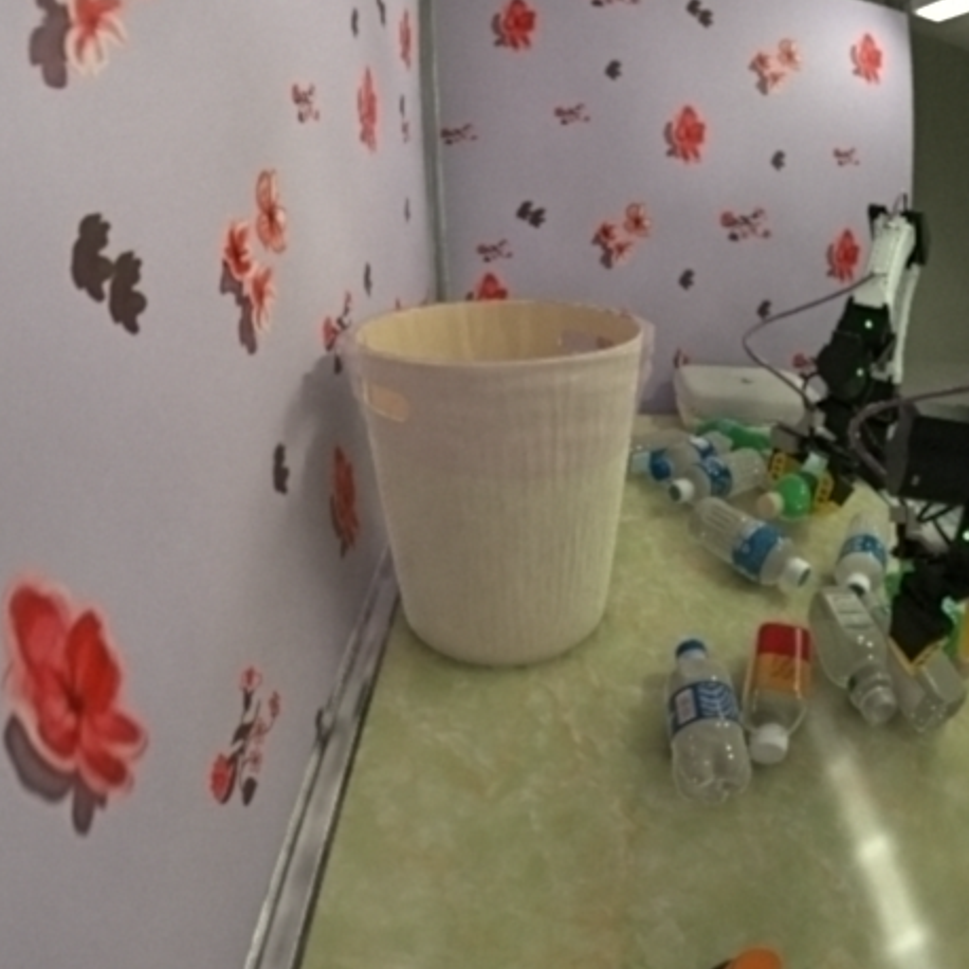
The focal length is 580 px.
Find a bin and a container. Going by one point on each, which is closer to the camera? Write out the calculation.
Bin: pixel (510, 589), depth ≈ 47.7 cm
Container: pixel (432, 362), depth ≈ 39.0 cm
Compare the depths: 39.0 < 47.7
Closer to the camera: container
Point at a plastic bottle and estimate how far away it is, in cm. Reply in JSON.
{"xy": [781, 707], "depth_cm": 39.6}
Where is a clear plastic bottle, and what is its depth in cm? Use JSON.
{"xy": [703, 483], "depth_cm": 75.3}
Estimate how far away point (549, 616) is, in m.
0.502
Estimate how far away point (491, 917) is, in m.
0.292
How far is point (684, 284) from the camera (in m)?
1.095
